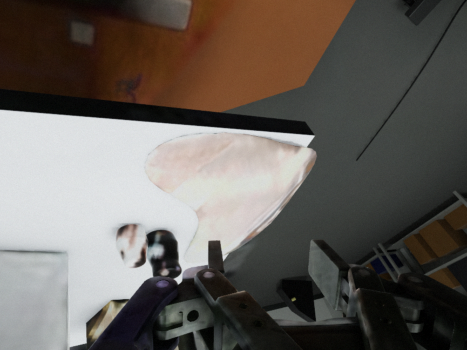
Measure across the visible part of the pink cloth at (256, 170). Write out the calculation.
Actual size ~ 19.3 cm
Endpoints: (184, 203), (309, 148)
Size in the image = sqrt((309 - 184)**2 + (203 - 148)**2) = 137 px
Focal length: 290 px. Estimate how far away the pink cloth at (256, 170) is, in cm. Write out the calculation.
Depth = focal length * actual size / size in the image = 290 * 19.3 / 137 = 40.9 cm
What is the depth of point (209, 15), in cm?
83.7
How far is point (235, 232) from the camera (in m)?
0.531
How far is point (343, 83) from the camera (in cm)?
122.0
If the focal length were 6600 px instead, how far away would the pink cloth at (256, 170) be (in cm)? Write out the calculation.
Depth = focal length * actual size / size in the image = 6600 * 19.3 / 137 = 929.8 cm
